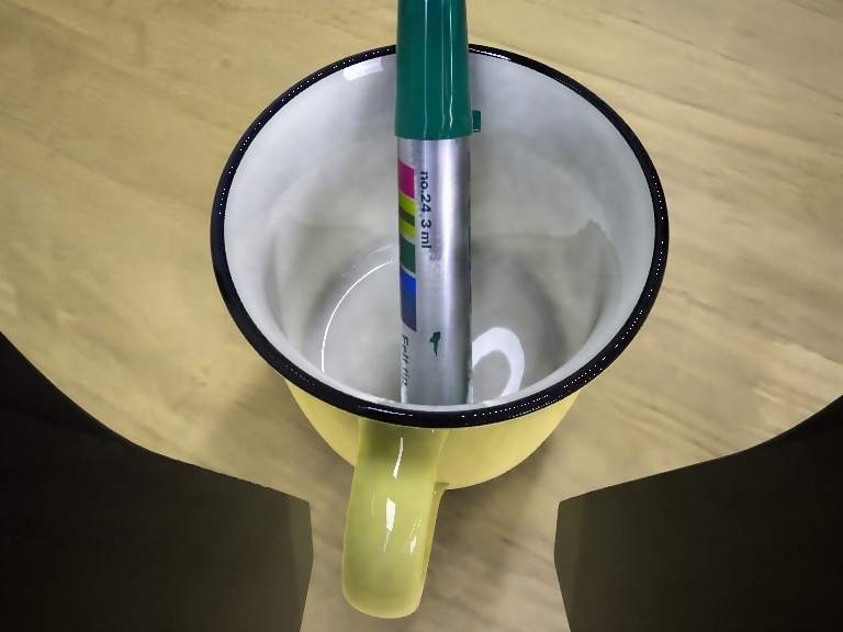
To bring the tool in line with pixel [163, 46], nudge it left.
In the wrist camera image, pointing straight at the marker pen near [440, 187] requires the gripper to move up.
In the wrist camera image, the vertical offset of pixel [374, 82] from the gripper's pointing line is 0.056 m up.
Only counting the approach direction, the marker pen near [440, 187] is forward of the fingertip plane by 0.073 m.
The separation between the fingertips and pixel [193, 318] measures 0.148 m.
The horizontal offset in the image from the tool tip to pixel [374, 82] is 0.013 m to the left.
